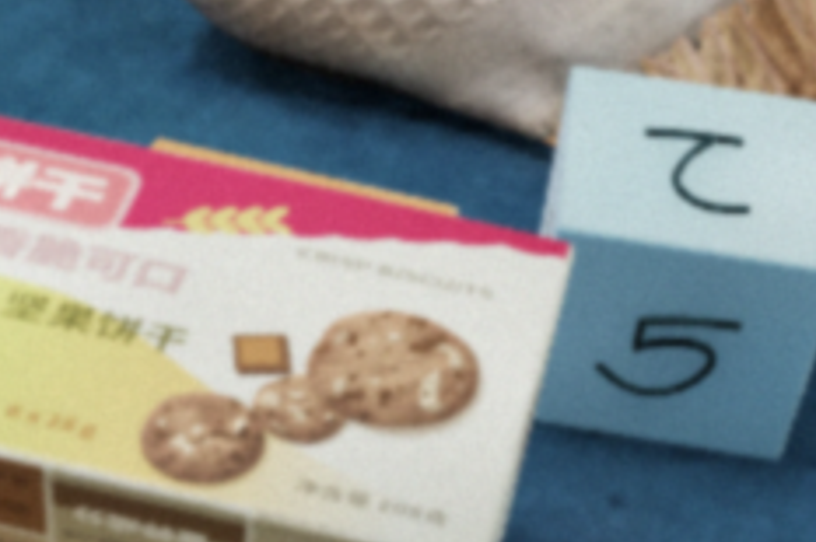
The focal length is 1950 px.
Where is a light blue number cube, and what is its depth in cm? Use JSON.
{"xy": [737, 295], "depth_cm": 48.6}
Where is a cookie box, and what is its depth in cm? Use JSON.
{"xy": [288, 480], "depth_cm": 37.8}
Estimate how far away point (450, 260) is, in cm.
42.6
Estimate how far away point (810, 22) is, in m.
0.596
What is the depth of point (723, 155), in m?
0.504
